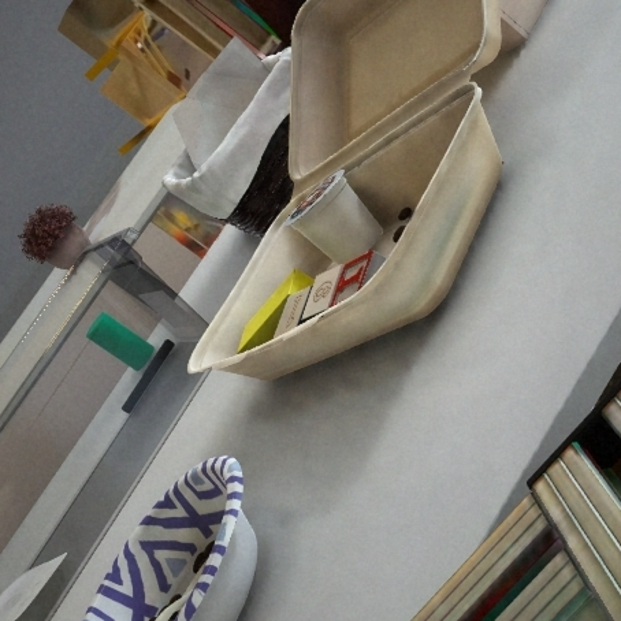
The range from the camera to the clear plastic bin seen at (78, 427) is 81 cm.
The range from the camera to the beige food container seen at (408, 125) is 65 cm.
The range from the camera to the small cup seen at (353, 231) is 69 cm.
The range from the camera to the surface at (292, 592) is 51 cm.
The range from the camera to the dark reddish potted plant seen at (43, 241) is 201 cm.
The range from the camera to the surface at (282, 194) is 92 cm.
